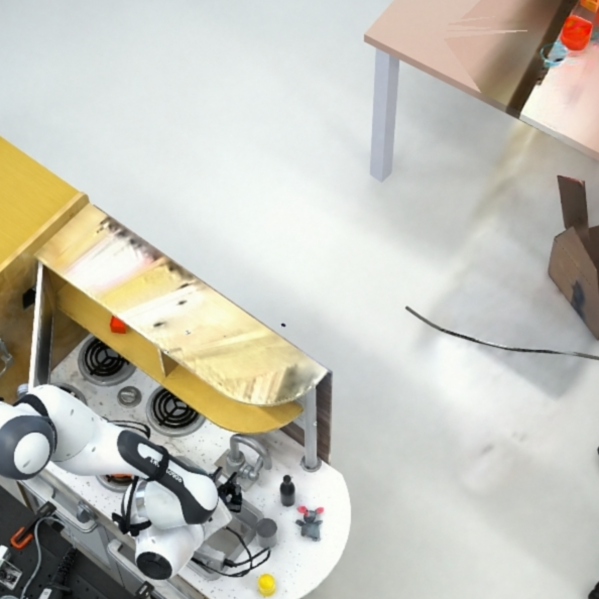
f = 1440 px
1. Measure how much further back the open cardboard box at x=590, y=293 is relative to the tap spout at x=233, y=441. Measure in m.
0.87
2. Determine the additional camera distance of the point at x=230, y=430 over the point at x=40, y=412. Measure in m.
0.47
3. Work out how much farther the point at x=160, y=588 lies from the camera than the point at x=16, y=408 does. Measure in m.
0.71
